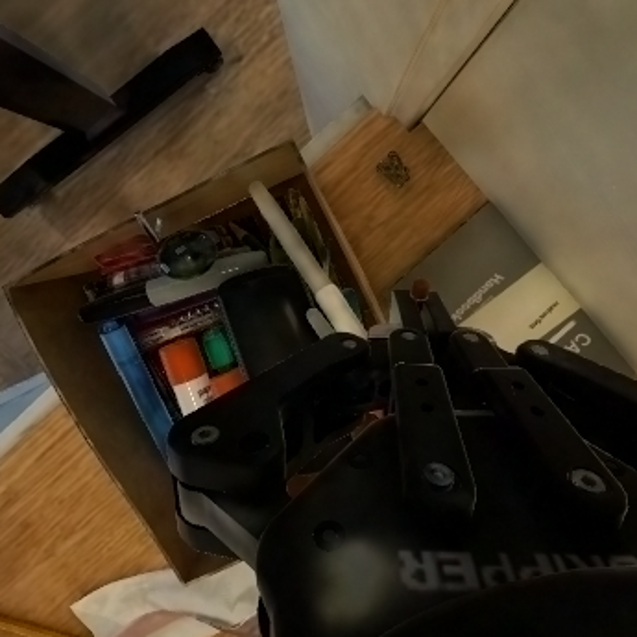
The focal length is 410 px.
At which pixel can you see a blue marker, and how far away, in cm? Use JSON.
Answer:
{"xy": [139, 386], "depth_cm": 30.4}

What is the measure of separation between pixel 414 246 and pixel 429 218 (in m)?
0.03

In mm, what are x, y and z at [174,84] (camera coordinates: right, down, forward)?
(-315, -529, 912)

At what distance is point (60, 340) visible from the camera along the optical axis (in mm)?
287

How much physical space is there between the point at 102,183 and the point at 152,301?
3.108ft

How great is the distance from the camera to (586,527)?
65 millimetres

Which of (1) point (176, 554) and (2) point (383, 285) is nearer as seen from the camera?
(1) point (176, 554)

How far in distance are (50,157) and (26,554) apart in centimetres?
85.0

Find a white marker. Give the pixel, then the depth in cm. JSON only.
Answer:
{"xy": [292, 242], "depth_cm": 27.6}

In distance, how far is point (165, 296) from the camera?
29.2 cm

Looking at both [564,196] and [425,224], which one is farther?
[425,224]

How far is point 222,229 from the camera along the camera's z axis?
0.33 m

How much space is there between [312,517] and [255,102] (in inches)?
43.96

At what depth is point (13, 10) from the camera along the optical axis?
989mm

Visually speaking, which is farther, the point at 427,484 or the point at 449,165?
the point at 449,165

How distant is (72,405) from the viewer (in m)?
0.28

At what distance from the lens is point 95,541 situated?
42.3 cm

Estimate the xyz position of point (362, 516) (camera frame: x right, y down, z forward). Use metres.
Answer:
(0.008, 0.032, 0.071)

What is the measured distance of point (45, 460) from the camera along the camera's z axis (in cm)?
40.7
